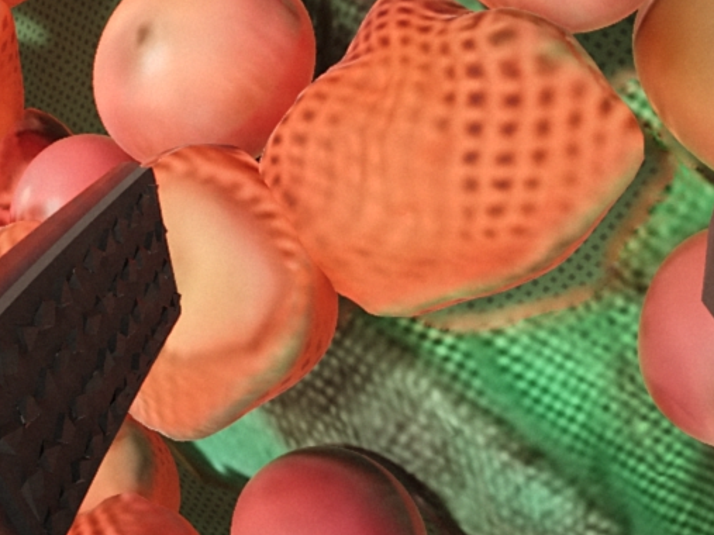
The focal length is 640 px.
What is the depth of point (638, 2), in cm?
17.3
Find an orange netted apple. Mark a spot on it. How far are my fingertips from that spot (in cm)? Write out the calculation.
Where the fingertips would meet: pixel (444, 234), depth ≈ 9.1 cm
Orange netted apple: pixel (528, 144), depth ≈ 16.9 cm
Forward = object depth - fingertip depth = 16.9 - 9.1 = 7.8 cm
Right of the fingertips ≈ 2.5 cm
Down from the fingertips ≈ -2.7 cm
Total distance = sqrt(forward^2 + right^2 + down^2) = sqrt(7.8^2 + 2.5^2 + (-2.7)^2) = 8.6 cm
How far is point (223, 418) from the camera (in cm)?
17.5
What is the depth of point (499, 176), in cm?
17.2
